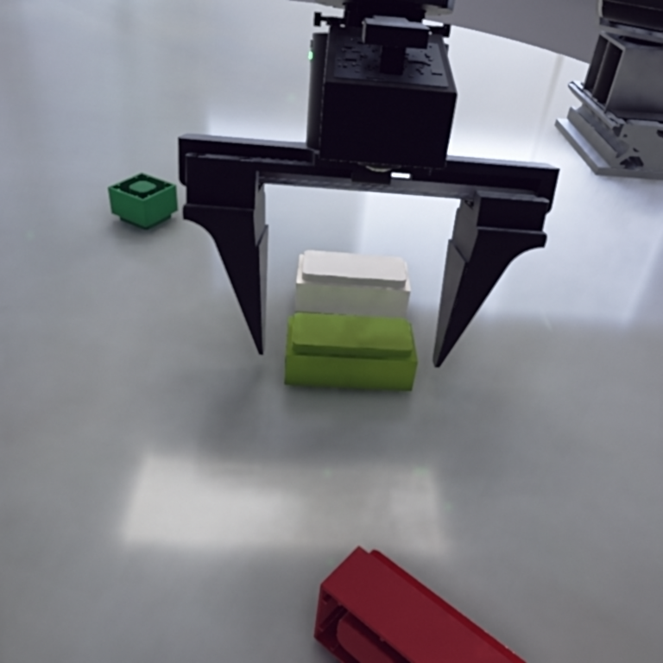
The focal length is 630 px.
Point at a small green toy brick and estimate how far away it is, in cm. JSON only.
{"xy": [134, 201], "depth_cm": 40.9}
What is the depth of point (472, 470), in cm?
27.7
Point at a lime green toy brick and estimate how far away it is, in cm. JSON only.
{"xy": [317, 358], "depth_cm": 30.0}
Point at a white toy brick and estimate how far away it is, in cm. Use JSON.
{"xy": [352, 275], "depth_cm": 35.0}
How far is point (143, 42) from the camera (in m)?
0.81
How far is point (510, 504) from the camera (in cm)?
26.4
